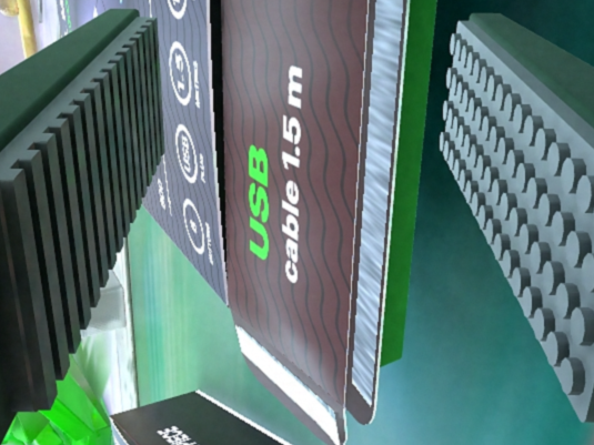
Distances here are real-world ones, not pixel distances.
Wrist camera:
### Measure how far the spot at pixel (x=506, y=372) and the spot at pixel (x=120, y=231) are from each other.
13.6 cm

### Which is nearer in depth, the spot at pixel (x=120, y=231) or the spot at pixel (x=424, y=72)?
the spot at pixel (x=120, y=231)

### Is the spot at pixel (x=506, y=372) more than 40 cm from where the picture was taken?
no

